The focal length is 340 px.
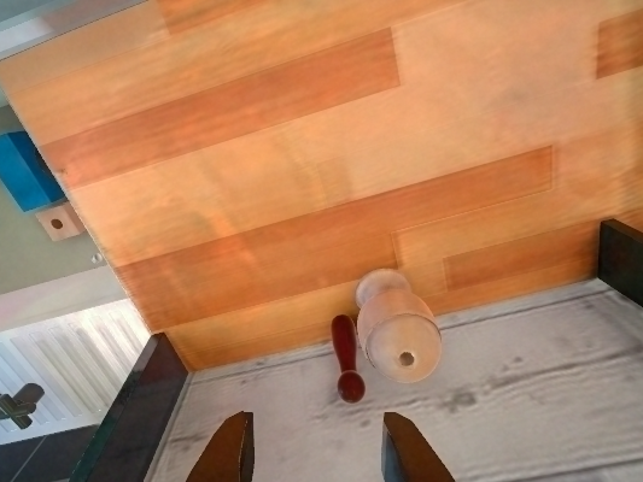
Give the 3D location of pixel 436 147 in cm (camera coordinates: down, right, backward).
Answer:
(-5.8, 7.1, -21.2)

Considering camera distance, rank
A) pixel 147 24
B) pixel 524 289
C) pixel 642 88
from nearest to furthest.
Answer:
pixel 147 24 → pixel 642 88 → pixel 524 289

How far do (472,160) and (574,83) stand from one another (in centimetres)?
6.7

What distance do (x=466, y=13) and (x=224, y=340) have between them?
0.269 m

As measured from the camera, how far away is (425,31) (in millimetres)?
186

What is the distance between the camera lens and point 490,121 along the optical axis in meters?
0.207

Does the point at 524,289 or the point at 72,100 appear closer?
the point at 72,100

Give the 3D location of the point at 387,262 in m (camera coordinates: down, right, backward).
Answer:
(0.015, 0.047, -0.244)

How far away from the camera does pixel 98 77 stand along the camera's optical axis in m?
0.188

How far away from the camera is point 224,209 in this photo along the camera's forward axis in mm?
223

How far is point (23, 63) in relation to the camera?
18.3cm

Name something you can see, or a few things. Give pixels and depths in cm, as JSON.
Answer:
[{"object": "wooden egg cup", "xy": [396, 297], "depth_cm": 20.6}, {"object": "blue block", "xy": [25, 177], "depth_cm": 27.0}, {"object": "dark red wooden handle", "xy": [348, 387], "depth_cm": 19.9}]

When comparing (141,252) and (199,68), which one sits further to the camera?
(141,252)

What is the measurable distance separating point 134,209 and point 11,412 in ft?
0.673

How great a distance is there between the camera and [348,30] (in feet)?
0.605

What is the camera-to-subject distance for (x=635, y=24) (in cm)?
19.0

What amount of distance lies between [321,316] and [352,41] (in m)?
0.185

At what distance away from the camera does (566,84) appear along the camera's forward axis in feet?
0.658
